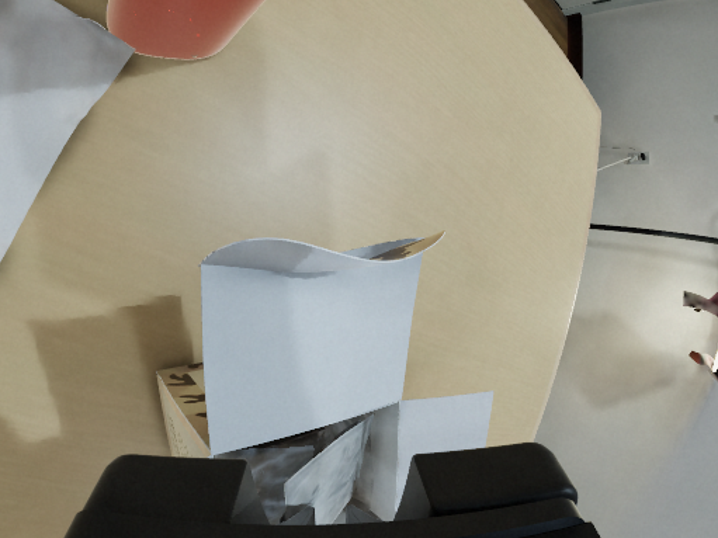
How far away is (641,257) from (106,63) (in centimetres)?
193.9

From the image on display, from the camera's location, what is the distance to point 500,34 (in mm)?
368

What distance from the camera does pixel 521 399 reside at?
16.95 inches

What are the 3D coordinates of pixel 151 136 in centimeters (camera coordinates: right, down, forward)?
(-10.7, -7.3, 19.2)

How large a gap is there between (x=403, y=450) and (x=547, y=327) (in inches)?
13.74

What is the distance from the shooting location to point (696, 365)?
1.23m

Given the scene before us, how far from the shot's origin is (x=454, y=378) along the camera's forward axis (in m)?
0.35

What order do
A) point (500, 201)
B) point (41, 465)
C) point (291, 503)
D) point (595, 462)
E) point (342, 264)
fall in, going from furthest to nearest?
1. point (595, 462)
2. point (500, 201)
3. point (41, 465)
4. point (291, 503)
5. point (342, 264)

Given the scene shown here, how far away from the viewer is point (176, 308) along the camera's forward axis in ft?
0.68

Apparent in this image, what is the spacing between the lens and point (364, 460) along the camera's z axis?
0.603ft

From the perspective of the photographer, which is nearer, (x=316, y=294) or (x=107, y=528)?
(x=107, y=528)

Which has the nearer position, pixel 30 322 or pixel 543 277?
pixel 30 322

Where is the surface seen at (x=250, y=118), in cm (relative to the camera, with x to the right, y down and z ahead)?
(-6.1, -8.9, 22.5)

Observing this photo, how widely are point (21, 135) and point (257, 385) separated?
0.545 ft

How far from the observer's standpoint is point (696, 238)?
3.932 ft

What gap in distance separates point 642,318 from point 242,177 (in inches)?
70.66

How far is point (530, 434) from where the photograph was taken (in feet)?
1.50
